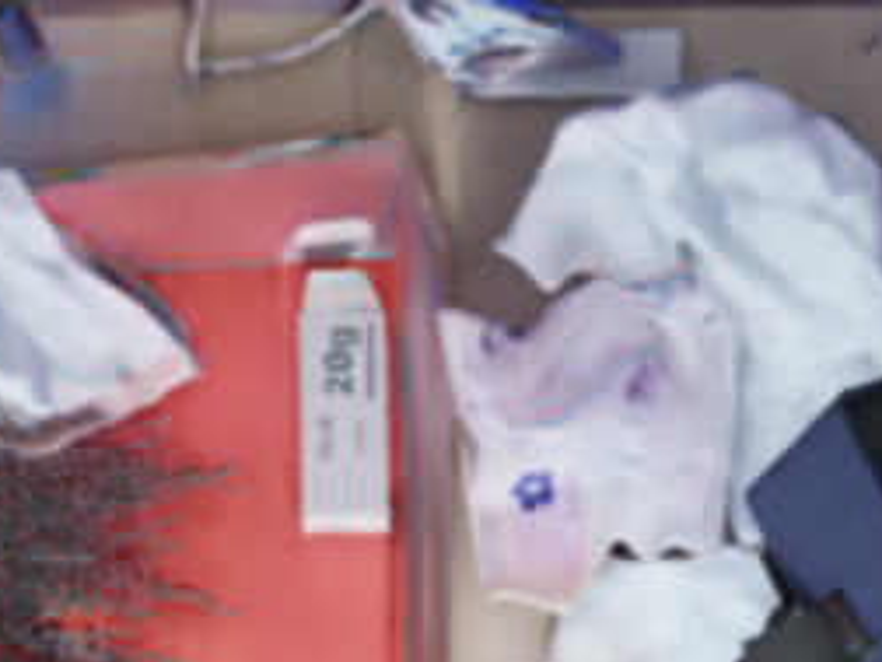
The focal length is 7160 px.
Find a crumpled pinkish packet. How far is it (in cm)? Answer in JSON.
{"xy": [540, 453], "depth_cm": 310.2}
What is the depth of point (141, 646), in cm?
313.2
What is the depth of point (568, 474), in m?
3.114
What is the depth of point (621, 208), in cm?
311.6
